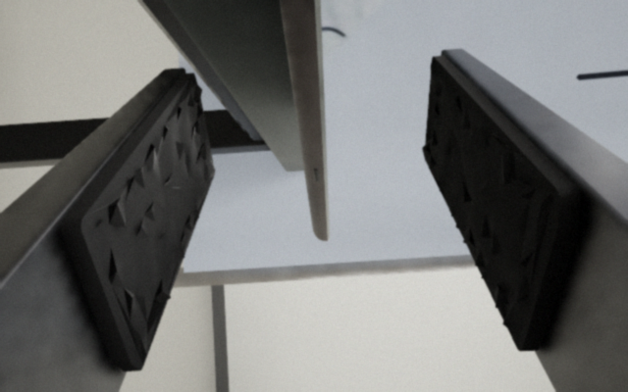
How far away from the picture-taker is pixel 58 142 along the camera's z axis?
16.36 inches

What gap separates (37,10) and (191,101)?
1478mm

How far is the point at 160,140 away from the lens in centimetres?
6.4

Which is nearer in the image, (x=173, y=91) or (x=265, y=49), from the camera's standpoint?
(x=173, y=91)

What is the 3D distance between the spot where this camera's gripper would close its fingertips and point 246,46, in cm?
5.4

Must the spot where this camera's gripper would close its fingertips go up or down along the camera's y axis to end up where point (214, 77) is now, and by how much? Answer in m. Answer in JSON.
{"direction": "up", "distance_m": 0.047}

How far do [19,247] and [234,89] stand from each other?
0.466 ft

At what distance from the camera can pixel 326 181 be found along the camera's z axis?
124 mm

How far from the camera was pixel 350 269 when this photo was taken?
0.48 metres

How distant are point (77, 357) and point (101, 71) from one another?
5.862 feet

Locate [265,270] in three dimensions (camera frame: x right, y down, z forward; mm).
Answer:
(-52, 80, 481)

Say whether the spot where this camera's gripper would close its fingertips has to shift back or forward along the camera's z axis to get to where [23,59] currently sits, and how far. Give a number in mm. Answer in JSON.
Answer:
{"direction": "forward", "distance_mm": 1087}

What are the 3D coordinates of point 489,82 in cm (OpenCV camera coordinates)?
(2.6, -1.7, 6.8)

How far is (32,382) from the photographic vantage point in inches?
1.50

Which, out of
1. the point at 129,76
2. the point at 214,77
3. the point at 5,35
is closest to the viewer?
the point at 214,77

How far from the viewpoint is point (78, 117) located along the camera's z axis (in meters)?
1.44

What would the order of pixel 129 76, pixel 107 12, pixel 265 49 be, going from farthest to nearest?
pixel 129 76, pixel 107 12, pixel 265 49

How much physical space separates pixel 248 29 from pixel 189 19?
0.02 meters

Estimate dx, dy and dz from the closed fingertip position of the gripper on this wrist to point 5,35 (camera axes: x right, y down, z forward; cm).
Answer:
(-76.1, -38.0, 102.5)

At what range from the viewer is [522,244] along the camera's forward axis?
0.166ft

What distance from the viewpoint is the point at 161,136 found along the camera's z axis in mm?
64

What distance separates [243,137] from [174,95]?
0.34m

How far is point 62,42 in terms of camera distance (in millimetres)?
1369

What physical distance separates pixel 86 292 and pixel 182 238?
1.00 inches

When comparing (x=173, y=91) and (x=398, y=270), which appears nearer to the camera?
(x=173, y=91)

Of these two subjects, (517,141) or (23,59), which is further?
(23,59)

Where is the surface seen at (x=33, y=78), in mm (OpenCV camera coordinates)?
(-753, -315, 1219)
